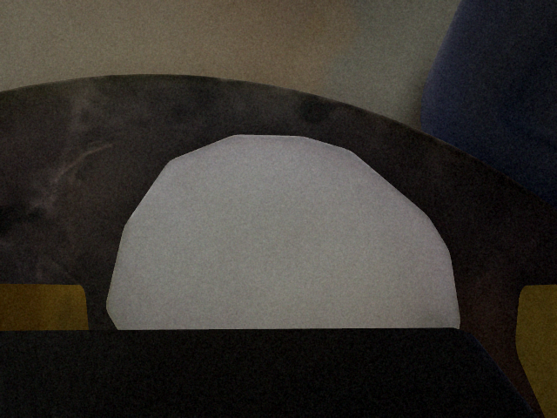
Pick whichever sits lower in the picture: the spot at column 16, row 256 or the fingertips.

In the picture, the fingertips appear lower than the spot at column 16, row 256.

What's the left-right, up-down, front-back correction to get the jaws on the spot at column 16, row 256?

The fingertips will meet the spot at column 16, row 256 after a gripper-frame move of 70 mm left, 3 mm up and 26 mm forward.

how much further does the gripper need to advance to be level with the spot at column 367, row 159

The axial distance from the jaws to the spot at column 367, row 159 is 44 mm.

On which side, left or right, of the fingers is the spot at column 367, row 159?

The spot at column 367, row 159 lies to the gripper's right.

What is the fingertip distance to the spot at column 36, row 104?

The spot at column 36, row 104 is located 97 mm from the end effector's fingertips.

